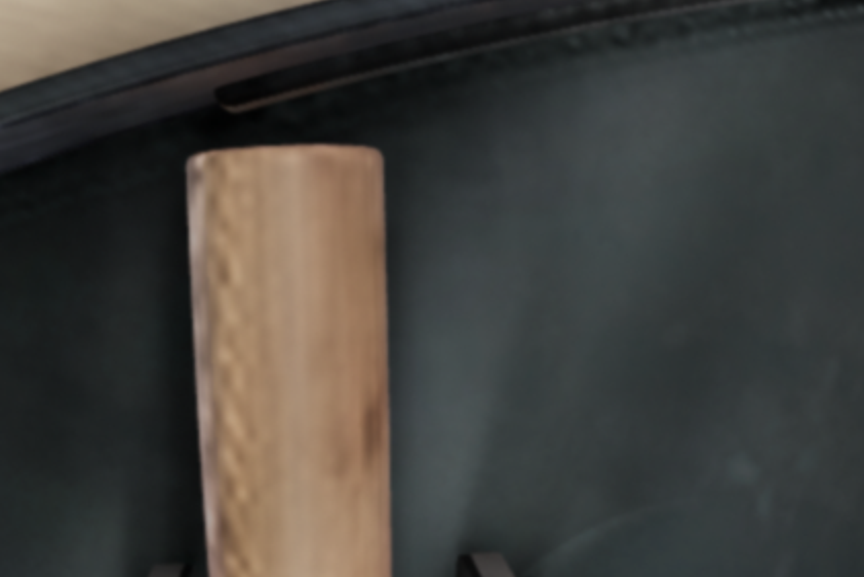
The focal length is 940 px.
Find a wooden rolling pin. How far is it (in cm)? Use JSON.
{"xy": [286, 249], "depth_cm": 11.8}
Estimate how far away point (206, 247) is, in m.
0.12
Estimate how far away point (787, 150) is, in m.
0.14
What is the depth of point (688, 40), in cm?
13.9
